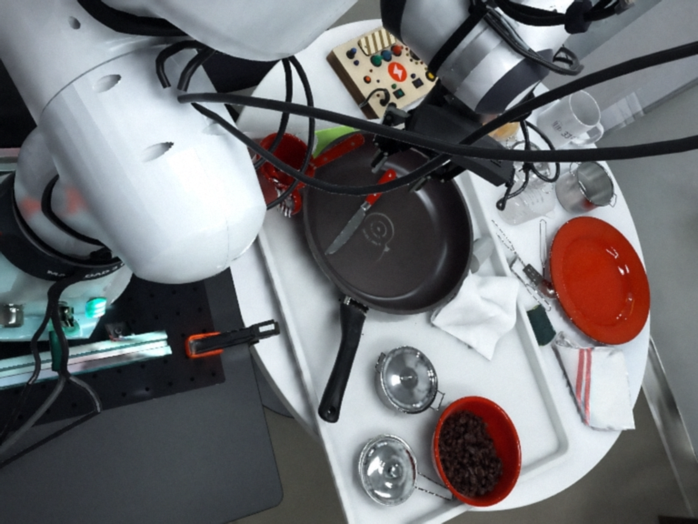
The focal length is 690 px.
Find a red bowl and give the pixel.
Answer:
(511, 456)

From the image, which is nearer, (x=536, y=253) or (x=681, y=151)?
(x=681, y=151)

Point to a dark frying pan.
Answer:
(428, 231)

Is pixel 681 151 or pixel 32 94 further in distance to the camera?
pixel 32 94

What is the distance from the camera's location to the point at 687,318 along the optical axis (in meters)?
2.20

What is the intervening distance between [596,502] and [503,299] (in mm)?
1268

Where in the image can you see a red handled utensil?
[355,137]

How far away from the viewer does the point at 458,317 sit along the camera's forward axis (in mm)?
1140

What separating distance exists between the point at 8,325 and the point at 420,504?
0.65 metres

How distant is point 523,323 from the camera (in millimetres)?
1208

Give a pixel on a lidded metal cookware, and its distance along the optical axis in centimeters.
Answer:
(379, 461), 98.8 centimeters

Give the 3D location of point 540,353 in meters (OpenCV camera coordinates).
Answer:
(0.332, 0.158, 1.201)

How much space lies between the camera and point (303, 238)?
1.08 meters

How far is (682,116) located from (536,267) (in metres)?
1.14

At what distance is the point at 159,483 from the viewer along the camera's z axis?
29.09 inches

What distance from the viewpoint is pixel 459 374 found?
44.91 inches

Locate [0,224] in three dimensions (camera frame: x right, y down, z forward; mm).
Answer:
(-291, -31, 577)

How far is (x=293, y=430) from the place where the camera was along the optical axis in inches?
69.15

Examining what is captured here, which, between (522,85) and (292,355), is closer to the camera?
(522,85)

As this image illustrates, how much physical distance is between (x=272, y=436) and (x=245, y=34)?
1498mm

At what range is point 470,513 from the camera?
192.0cm

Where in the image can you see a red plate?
(597, 283)

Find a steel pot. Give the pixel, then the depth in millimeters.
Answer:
(598,190), 1399 millimeters
